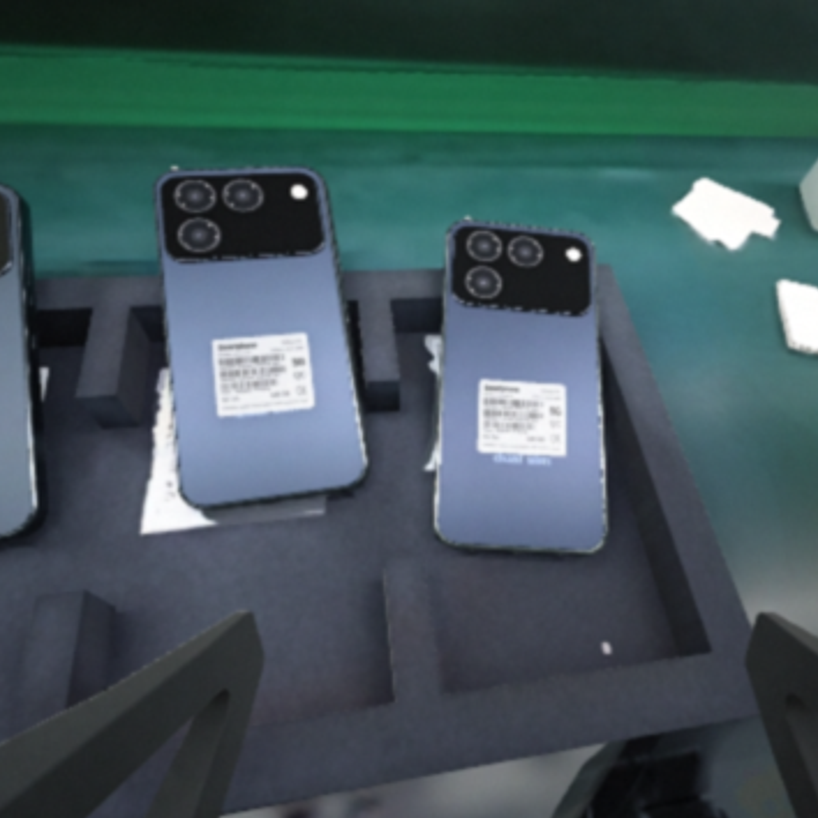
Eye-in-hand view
Determine whether the gripper is lined up with pixel x=310, y=502 to a tolerance of 47 millimetres.
1) No
2) Yes
-> 1
Where's the blue-grey smartphone at x=246, y=391 relative to the claw, left or right?
1) right
2) left
-> 2
remaining fingertip advance to the blue-grey smartphone at x=246, y=391?
1) 137 millimetres
2) 496 millimetres
3) 944 millimetres
4) 261 millimetres
-> 1
As seen by the hand camera, should the hand move up or down to line up on the flat white scrap at x=705, y=202?
1) up
2) down
-> 1
If the end effector travels 200 millimetres straight along where it's pointed, does it stop short of the flat white scrap at x=705, y=202?
1) Yes
2) No
-> 1
